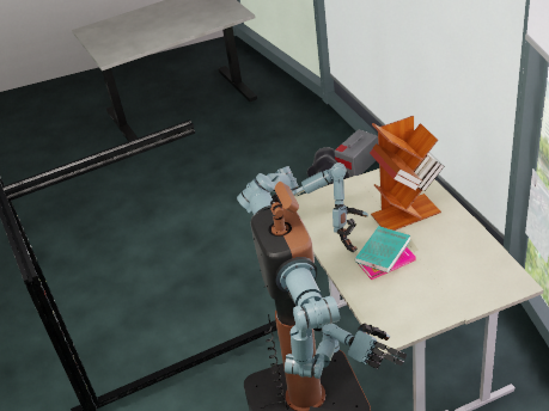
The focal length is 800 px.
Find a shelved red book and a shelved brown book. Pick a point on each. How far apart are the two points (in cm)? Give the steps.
Shelved red book: at (404, 182), depth ≈ 357.2 cm
Shelved brown book: at (392, 158), depth ≈ 362.0 cm
Offset across the image ≈ 12.1 cm
Depth offset = 362.0 − 357.2 = 4.8 cm
Distance = √(offset across the image² + depth offset²) = √(12.1² + 4.8²) = 13.0 cm
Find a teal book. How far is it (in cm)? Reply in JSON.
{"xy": [390, 244], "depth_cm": 371.4}
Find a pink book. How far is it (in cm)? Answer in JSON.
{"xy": [408, 258], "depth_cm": 367.4}
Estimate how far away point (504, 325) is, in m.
4.405
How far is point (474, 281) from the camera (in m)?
3.567
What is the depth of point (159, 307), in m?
4.764
